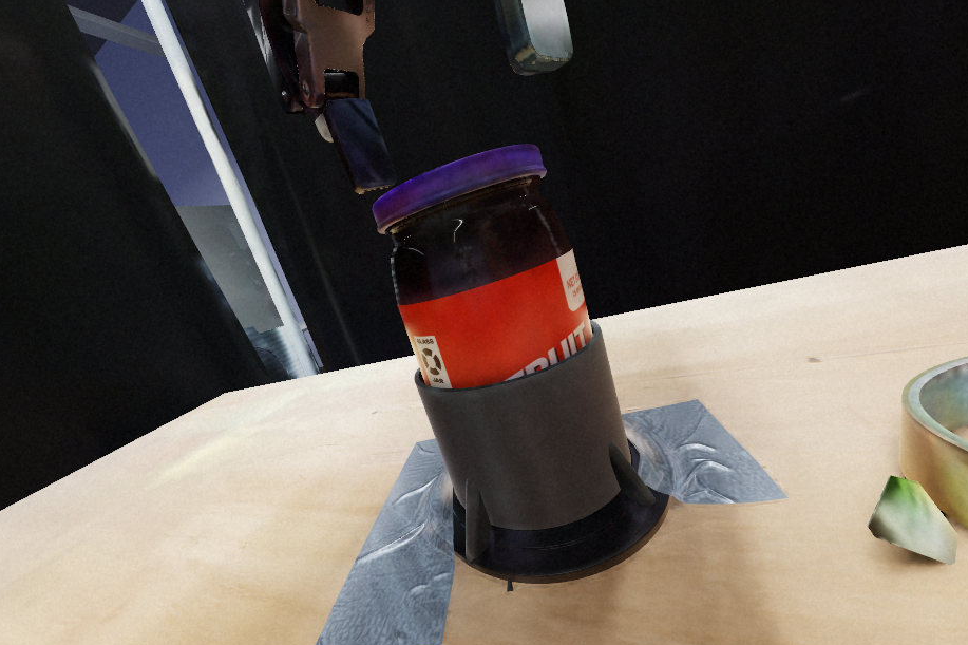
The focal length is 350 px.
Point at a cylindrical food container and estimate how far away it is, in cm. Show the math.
Position in the image: (478, 260)
Opposite edges: (457, 196), (518, 377)
Size in the image = √((518 - 457)² + (377 - 196)²) = 191 px
Physical size ≈ 6.0 cm
Distance = focal length × physical size / size in the image = 350 × 6.0 / 191 = 11.0 cm
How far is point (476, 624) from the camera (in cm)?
11.3
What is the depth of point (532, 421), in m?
0.116
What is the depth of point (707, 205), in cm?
50.6
